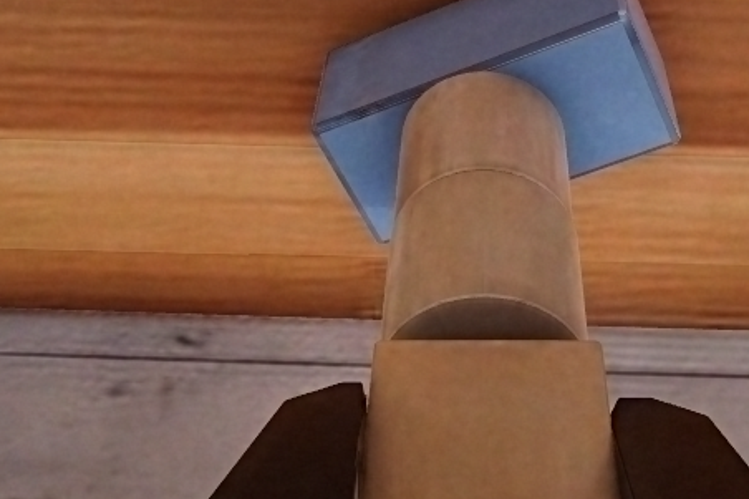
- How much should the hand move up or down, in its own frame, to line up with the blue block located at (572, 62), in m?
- It's 0.03 metres up in the gripper's frame.
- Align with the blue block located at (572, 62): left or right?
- Easy: right.
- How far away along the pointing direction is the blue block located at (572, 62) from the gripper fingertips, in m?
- Roughly 0.07 metres.
